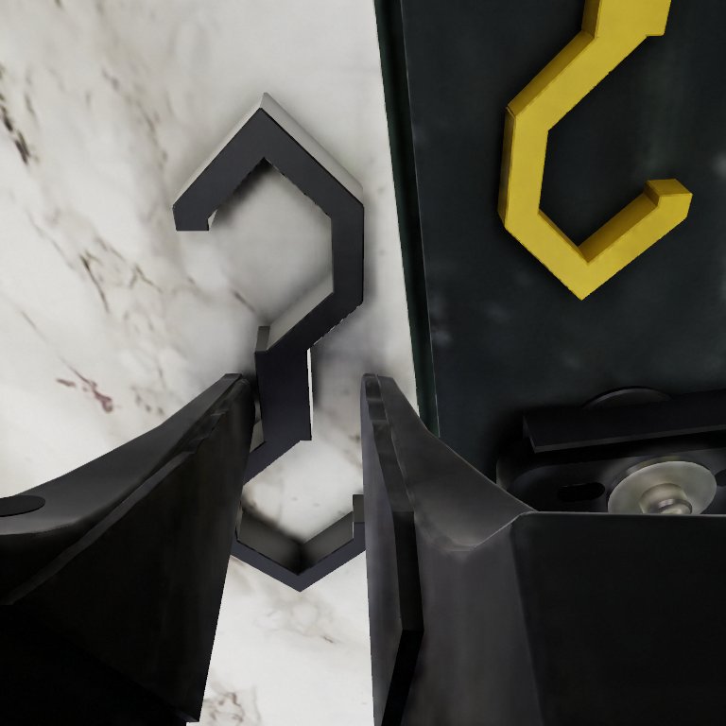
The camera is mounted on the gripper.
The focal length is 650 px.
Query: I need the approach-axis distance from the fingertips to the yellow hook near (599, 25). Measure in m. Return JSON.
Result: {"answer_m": 0.020}
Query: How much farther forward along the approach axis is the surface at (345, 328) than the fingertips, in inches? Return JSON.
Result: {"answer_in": 0.3}
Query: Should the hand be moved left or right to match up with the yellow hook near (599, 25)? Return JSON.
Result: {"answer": "right"}
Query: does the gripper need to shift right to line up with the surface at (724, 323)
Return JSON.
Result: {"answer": true}
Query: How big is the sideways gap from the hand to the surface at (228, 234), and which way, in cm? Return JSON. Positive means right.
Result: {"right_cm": -1.5}
